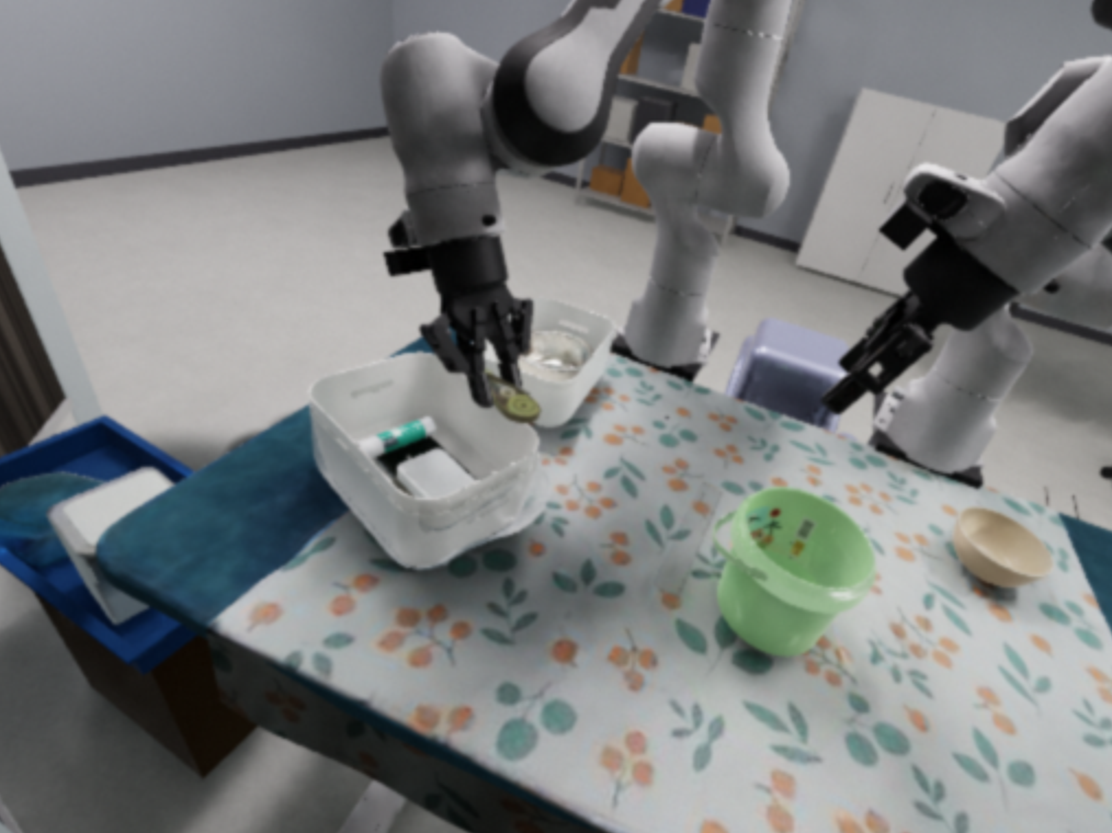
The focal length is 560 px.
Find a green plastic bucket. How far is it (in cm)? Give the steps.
Location: (827, 566)
Endpoints: (726, 619), (844, 511)
Apparent size = √((844 - 726)² + (619 - 511)²) = 160 px
Physical size ≈ 17.4 cm
Distance from the camera = focal length × physical size / apparent size = 560 × 17.4 / 160 = 60.9 cm
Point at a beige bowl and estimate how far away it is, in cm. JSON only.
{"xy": [1001, 546], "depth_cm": 77.9}
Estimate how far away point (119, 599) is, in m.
0.80
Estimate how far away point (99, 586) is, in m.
0.77
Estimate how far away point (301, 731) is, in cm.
51.9
